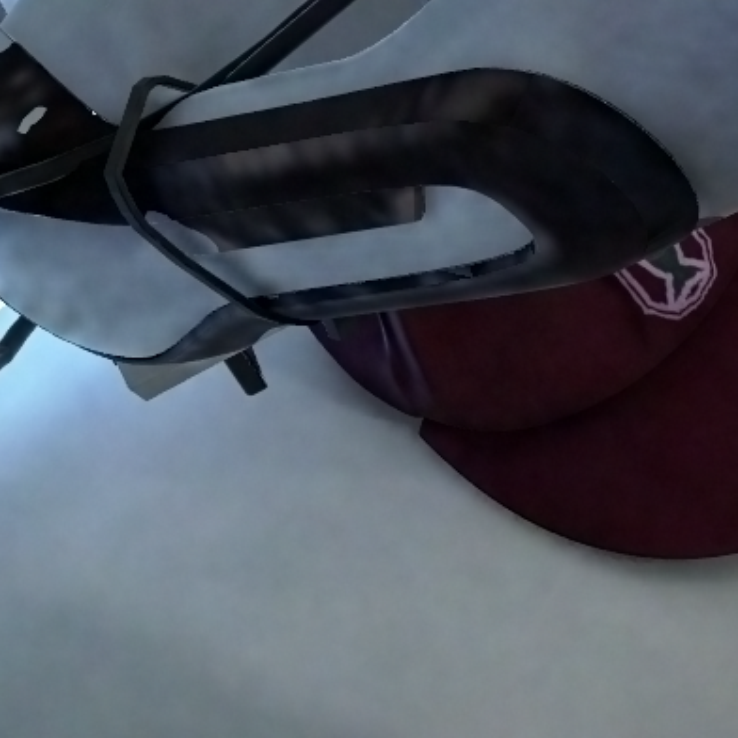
Which one is farther, camera-wise: point column 452, row 447 or point column 426, row 8? -> point column 452, row 447
Which would the camera see as farther away: point column 569, row 27 or point column 577, row 432? -> point column 577, row 432
Find the distance between point column 298, row 196 and the camera. Use cm. -> around 86.8 centimetres
How much is the distance from point column 514, row 8 to point column 577, row 432? Use cm. -> around 51.4 centimetres
Camera-to-point column 514, row 8 range? Use cm. -> around 81.3 centimetres
How far is point column 501, row 275 from where the picture was taken? Use cm. -> around 85.6 centimetres
